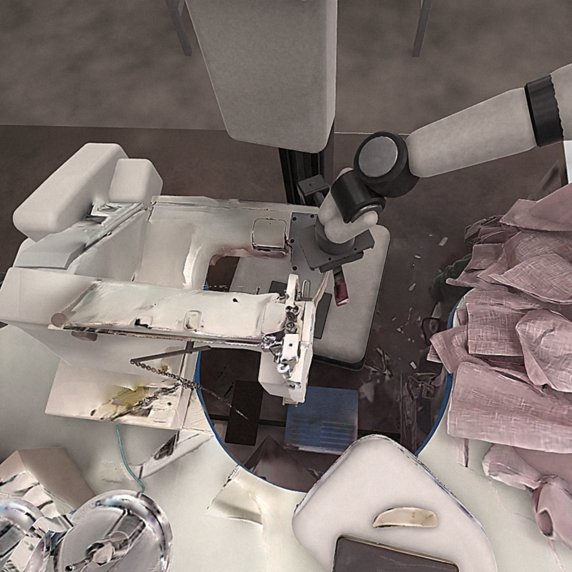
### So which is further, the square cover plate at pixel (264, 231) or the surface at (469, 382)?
square cover plate at pixel (264, 231)

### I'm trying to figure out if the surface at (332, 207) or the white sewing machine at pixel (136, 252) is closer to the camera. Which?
surface at (332, 207)

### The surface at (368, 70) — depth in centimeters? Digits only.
195.1

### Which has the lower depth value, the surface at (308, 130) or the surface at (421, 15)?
surface at (308, 130)

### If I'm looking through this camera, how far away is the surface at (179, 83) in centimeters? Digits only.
202.3

